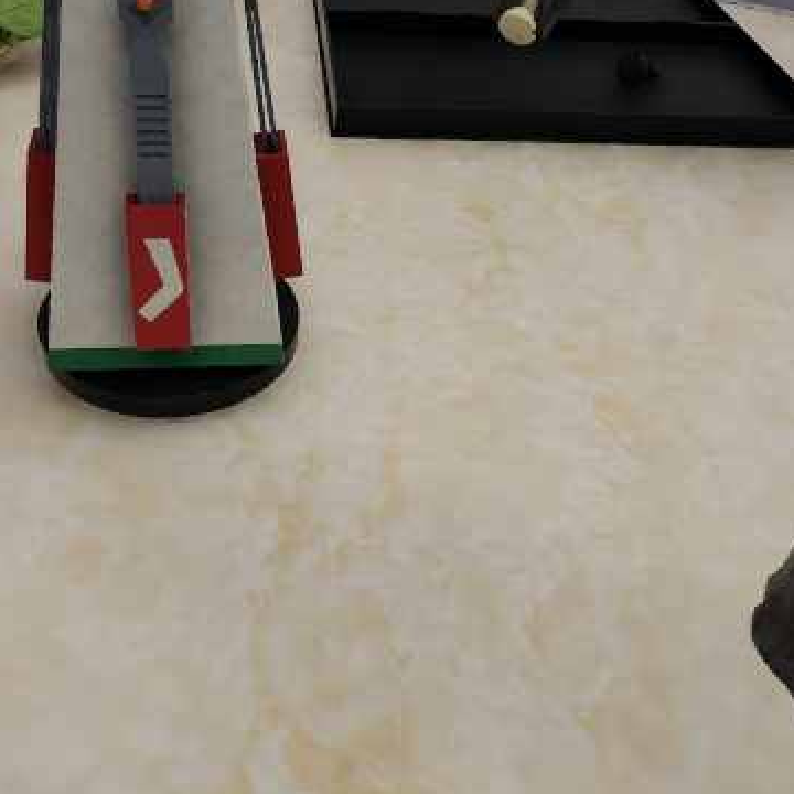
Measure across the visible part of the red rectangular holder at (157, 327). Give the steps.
Real size: about 2.1 cm
Edge pixels: (130, 272), (189, 269)
Apparent size = sqrt((189 - 130)^2 + (272 - 269)^2) = 59 px
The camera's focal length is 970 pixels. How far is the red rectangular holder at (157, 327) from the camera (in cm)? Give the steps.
Depth = focal length * real size / apparent size = 970 * 2.1 / 59 = 34.5 cm
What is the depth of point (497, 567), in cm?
34.5
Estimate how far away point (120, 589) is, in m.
0.327
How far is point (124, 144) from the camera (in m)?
0.336
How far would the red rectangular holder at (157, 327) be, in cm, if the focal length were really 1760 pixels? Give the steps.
Depth = focal length * real size / apparent size = 1760 * 2.1 / 59 = 62.6 cm
